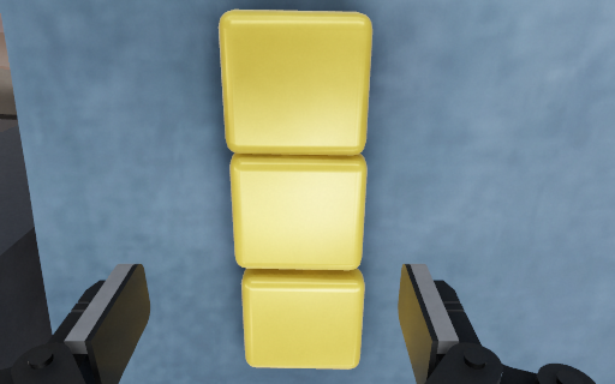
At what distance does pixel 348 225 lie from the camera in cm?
22.8

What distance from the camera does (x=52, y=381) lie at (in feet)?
0.321

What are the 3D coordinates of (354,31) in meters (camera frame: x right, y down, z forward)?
(0.020, -0.068, 0.192)

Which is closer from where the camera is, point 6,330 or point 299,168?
point 299,168

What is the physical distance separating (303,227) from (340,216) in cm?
1.9

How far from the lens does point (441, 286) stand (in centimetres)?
13.7

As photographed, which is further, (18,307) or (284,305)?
(18,307)

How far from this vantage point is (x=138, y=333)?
0.141m

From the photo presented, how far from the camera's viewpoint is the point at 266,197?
0.727ft

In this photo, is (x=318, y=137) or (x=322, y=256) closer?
(x=318, y=137)

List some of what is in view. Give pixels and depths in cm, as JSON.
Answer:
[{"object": "yellow square block", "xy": [276, 82], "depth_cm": 20.0}]

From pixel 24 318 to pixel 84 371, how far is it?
33.6 centimetres

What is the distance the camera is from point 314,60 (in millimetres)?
196

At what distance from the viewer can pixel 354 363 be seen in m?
0.264

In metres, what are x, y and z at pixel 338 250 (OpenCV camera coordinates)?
(0.016, 0.030, 0.233)

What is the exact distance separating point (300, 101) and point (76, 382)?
14.1cm

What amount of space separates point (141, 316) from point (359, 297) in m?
0.132

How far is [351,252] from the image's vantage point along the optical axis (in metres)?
0.234
